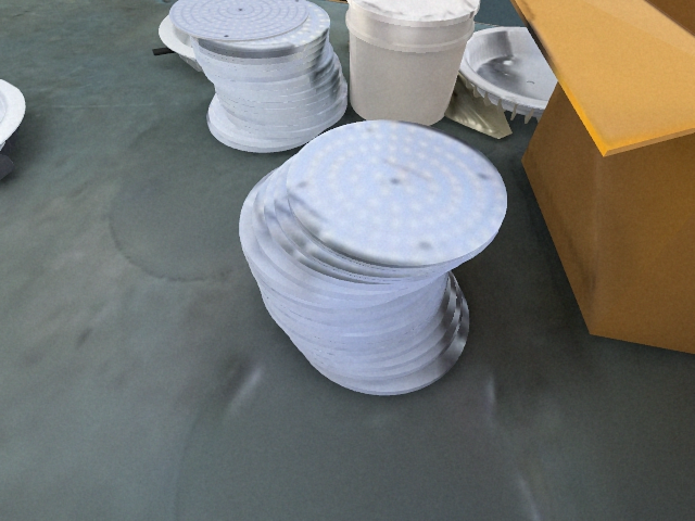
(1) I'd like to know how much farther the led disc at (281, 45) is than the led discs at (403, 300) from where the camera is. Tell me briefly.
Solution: 10.8 centimetres more distance.
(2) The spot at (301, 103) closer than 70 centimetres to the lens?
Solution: Yes
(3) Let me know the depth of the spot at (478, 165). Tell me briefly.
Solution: Somewhere near 22.9 centimetres.
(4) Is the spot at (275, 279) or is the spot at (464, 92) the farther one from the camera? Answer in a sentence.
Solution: The spot at (464, 92) sits farther back.
